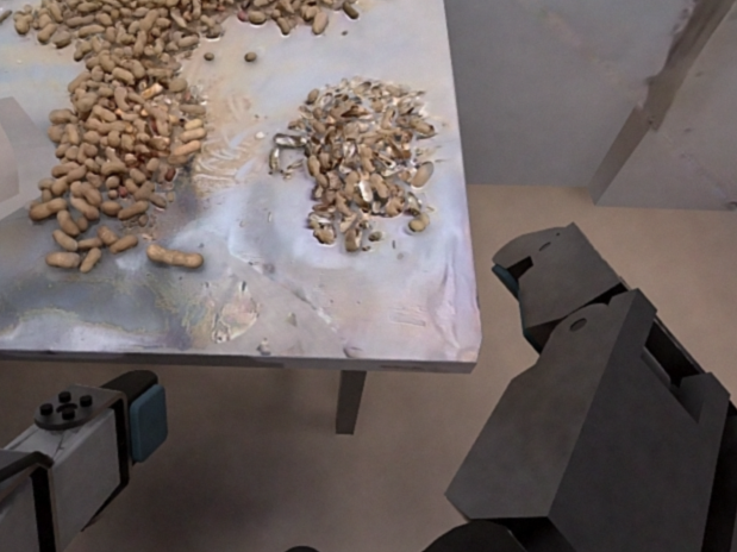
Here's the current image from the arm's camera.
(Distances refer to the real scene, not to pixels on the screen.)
Point (74, 224) from point (695, 513), distance?
=> Approx. 654 mm
Can you tell how far point (711, 541) is from the camera?
=> Approx. 113 mm
Guess how far point (637, 457) is from the lens.
=> Approx. 104 mm
Tell me the distance between the camera and point (695, 513).
=> Approx. 108 mm
Tell me whether point (74, 224) is closer to the camera than point (678, 441). Reply YES or NO.
=> NO
depth from camera for point (168, 76)
=> Approx. 748 mm
